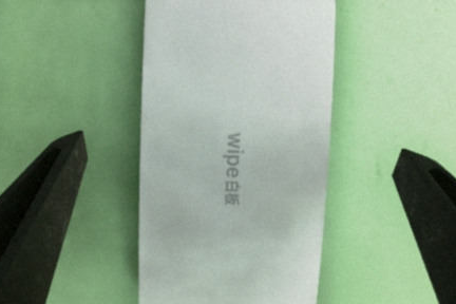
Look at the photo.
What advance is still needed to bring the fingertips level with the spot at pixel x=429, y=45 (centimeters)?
5.7 cm
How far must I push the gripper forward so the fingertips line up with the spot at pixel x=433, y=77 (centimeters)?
5.1 cm
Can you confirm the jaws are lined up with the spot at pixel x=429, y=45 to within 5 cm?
no
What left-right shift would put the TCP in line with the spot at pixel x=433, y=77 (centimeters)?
right: 7.2 cm
